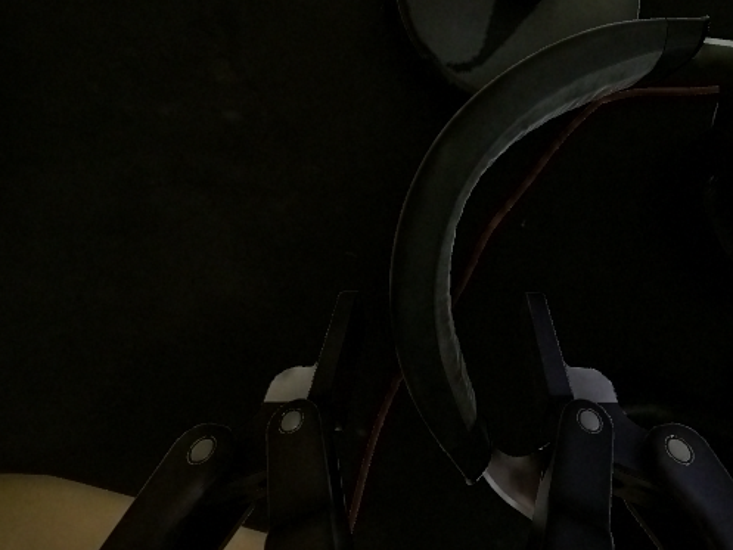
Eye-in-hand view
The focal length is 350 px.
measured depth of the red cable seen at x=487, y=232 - 0.166m
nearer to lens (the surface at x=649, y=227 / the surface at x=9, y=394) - The surface at x=649, y=227
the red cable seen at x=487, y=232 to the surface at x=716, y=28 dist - 0.176m
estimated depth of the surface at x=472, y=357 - 0.181m
